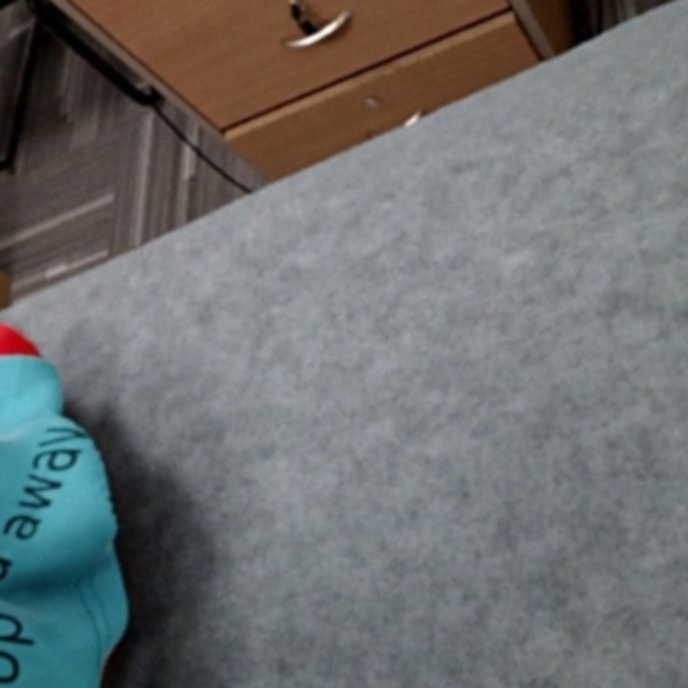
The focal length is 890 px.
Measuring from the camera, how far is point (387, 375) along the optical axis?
430mm

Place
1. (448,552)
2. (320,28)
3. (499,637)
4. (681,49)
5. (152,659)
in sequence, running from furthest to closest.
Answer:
(320,28), (152,659), (681,49), (448,552), (499,637)

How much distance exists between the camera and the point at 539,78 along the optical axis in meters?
0.448

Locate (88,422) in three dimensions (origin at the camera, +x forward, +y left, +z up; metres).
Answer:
(0.538, 0.153, -0.047)

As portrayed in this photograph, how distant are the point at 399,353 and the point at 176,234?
0.646ft

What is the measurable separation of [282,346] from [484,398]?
0.126m

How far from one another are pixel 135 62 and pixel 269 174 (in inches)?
12.04

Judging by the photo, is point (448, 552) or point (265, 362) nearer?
point (448, 552)

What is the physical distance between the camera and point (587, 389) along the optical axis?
0.371 meters

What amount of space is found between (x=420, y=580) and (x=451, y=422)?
0.235ft

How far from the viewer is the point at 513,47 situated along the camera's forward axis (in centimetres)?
125.1

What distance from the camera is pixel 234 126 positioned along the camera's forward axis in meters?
1.491

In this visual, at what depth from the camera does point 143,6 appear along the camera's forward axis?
1.215 meters

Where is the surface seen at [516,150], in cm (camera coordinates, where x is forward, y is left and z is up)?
(43.8, -8.6, 9.6)

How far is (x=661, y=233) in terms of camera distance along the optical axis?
1.244 ft

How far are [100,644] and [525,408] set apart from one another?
0.713 feet

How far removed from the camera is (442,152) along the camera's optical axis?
1.523 ft

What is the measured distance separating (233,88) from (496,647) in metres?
1.150

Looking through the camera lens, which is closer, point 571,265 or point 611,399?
point 611,399

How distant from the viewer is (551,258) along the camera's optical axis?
1.327ft

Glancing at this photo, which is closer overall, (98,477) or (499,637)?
(499,637)

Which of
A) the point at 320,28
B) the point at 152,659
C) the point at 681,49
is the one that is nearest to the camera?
the point at 681,49

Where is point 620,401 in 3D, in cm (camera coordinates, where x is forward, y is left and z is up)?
(36.1, -11.4, -2.4)
